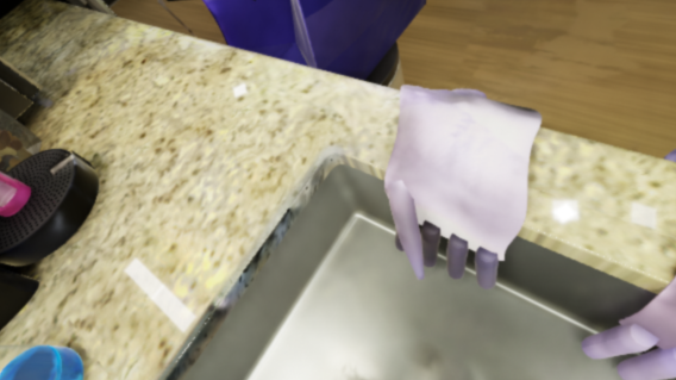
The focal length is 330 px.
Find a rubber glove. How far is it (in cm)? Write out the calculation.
Position in the image: (444, 155)
Endpoints: (385, 174), (527, 197)
Apparent span = √((527 − 385)² + (197 − 174)²) = 144 px
Actual span ≈ 10.1 cm
Depth = focal length × actual span ÷ apparent span = 330 × 10.1 ÷ 144 = 23.1 cm
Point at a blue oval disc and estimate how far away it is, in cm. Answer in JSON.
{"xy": [44, 379], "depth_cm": 23.3}
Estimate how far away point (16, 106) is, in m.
0.449
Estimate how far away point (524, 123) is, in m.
0.253
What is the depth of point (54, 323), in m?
0.293
